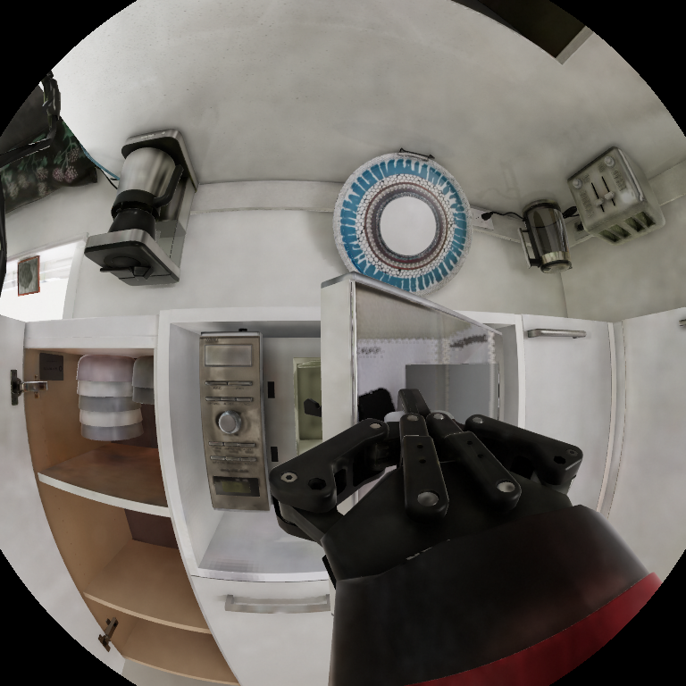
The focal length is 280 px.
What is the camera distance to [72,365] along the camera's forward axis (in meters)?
0.44

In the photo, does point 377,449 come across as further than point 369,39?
No

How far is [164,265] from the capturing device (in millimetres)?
542

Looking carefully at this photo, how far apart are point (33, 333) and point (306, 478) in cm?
61.5

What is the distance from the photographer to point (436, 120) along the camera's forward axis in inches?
19.23

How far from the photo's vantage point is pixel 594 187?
1.577 ft

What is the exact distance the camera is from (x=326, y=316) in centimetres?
16.5

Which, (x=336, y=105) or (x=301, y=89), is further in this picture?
(x=336, y=105)

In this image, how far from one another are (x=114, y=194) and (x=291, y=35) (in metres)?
0.84

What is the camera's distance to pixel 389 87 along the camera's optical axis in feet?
1.32

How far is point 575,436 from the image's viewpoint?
0.43 m

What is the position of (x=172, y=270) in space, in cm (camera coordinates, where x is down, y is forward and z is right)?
(-18.6, 59.4, -43.4)

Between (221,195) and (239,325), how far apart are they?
1.929 ft

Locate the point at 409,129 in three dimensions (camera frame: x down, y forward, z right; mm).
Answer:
(-535, 531, 167)

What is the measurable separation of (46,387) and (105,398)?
0.500ft

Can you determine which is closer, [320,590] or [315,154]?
[320,590]

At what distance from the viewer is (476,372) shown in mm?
297
